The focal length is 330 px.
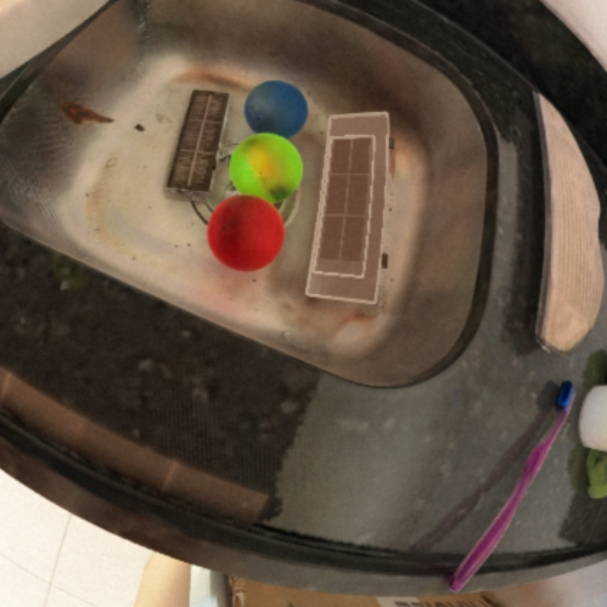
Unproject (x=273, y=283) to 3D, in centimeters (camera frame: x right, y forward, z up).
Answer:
(-3.0, 32.9, 2.0)

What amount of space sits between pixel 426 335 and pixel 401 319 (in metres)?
0.05

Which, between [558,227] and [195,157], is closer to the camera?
[558,227]

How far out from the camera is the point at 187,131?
31.4cm

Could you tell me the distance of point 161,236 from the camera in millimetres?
303

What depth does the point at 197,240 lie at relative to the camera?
31.5 cm

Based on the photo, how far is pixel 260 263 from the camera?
0.908 feet

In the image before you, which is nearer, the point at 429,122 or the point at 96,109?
the point at 96,109

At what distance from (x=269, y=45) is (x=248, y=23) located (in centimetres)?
3.5

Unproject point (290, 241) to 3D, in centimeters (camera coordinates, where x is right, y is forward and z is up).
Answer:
(-1.3, 34.3, 6.5)

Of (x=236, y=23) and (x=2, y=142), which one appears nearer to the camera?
(x=2, y=142)

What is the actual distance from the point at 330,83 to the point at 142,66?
0.22 metres

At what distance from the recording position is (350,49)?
27.7 cm

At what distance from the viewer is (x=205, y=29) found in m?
0.28

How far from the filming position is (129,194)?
0.30 m

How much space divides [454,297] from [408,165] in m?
0.20

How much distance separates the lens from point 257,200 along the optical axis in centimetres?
26.7
